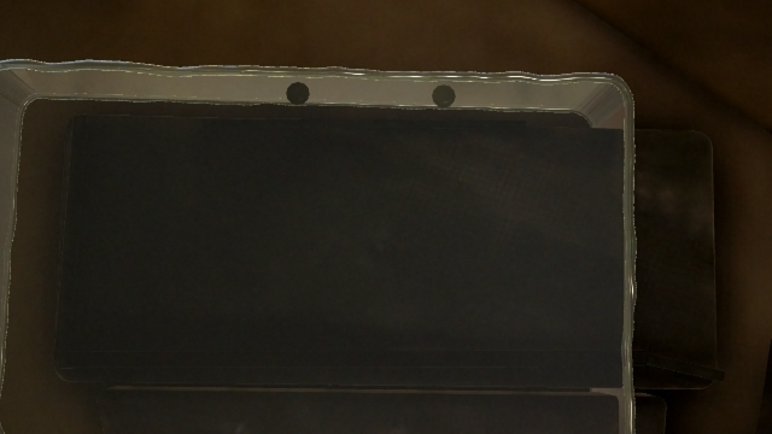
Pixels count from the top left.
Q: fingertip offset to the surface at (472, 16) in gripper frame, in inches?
right by 0.7 inches, up by 1.2 inches and forward by 1.0 inches
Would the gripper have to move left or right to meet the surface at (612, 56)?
right
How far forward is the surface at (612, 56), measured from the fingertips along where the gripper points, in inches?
0.9 inches
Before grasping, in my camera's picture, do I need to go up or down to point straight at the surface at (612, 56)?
up
